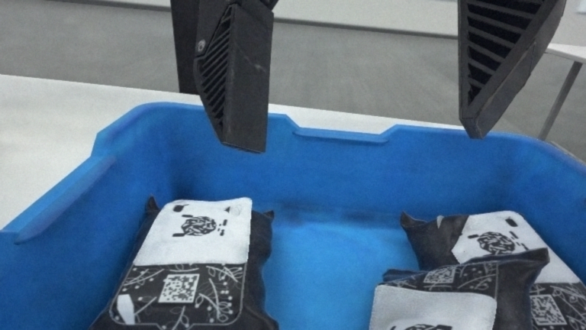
Prompt: What's the camera depth reading for the white table near x=581, y=56?
A: 580.0 cm
B: 150.1 cm
C: 295.1 cm
D: 76.4 cm
Response: B: 150.1 cm

Prompt: What's the camera depth reading for the spot at x=5, y=77?
A: 75.3 cm
B: 52.7 cm
Response: B: 52.7 cm

Prompt: What's the camera depth reading for the spot at x=379, y=297?
A: 16.3 cm
B: 25.9 cm
Response: A: 16.3 cm

Prompt: What's the camera depth reading for the spot at x=494, y=86?
A: 13.0 cm
B: 8.1 cm
Response: B: 8.1 cm

Prompt: What's the camera depth reading for the spot at x=431, y=247?
A: 32.2 cm
B: 22.2 cm
Response: B: 22.2 cm

Prompt: What's the camera depth reading for the spot at x=182, y=259?
A: 35.1 cm
B: 16.1 cm
Response: B: 16.1 cm

Prompt: In the actual world, the white table near x=581, y=56 is how far from the spot at x=431, y=247?
A: 184.7 cm
B: 101.3 cm
Response: A: 184.7 cm

Prompt: Compute the norm of the vector from the spot at x=182, y=259 to the spot at x=5, y=77.
A: 57.6 cm
B: 26.8 cm
C: 265.4 cm
D: 123.6 cm
Response: A: 57.6 cm

